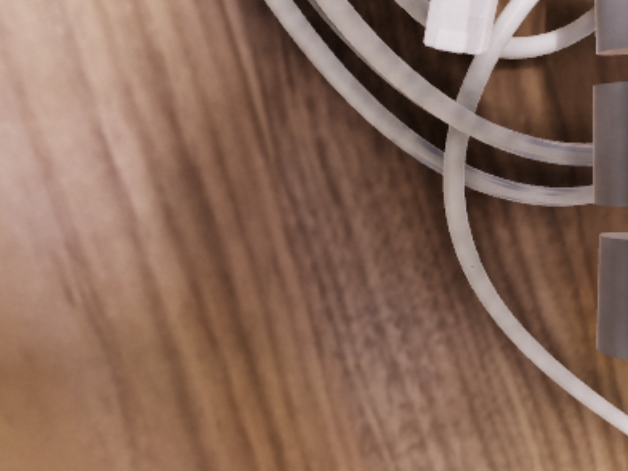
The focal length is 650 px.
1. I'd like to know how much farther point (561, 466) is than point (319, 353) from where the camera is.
1.5 in
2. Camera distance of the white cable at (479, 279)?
6.3 in
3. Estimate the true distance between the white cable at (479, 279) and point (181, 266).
2.8 in
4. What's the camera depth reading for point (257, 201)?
5.7 in
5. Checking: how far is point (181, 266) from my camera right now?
5.7 in
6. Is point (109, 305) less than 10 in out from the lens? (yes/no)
yes
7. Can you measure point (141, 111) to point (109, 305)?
1.7 in
